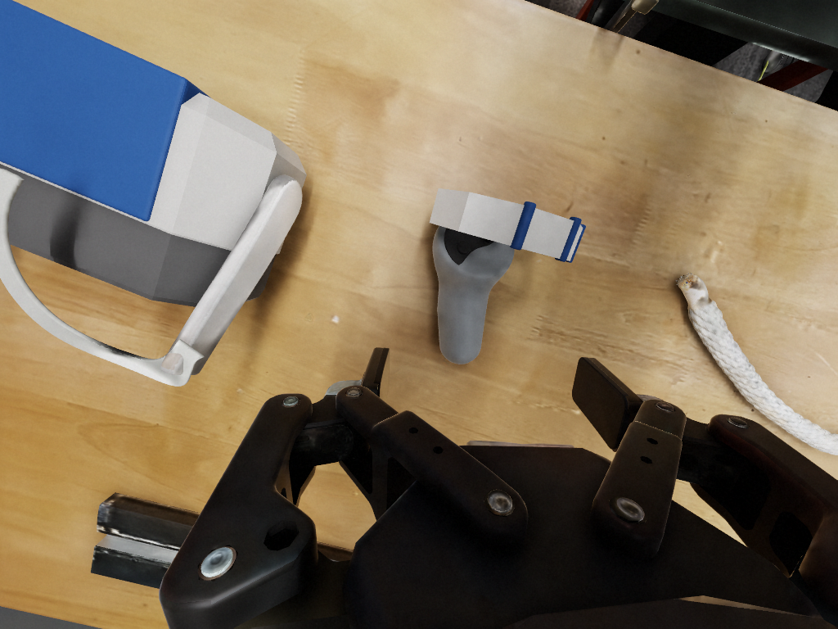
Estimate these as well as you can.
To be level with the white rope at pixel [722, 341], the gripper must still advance 9 centimeters.
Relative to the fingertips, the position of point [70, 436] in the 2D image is lower.
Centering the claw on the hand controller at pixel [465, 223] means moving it 1 centimeter to the left and 6 centimeters up.
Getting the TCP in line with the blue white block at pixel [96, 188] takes 18 centimeters to the left and 8 centimeters up.
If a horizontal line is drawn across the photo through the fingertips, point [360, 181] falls above it.
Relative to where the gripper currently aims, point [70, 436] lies 32 centimeters to the left and 11 centimeters down.
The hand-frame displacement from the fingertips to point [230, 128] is 12 centimeters to the left, 11 centimeters up and 2 centimeters forward.
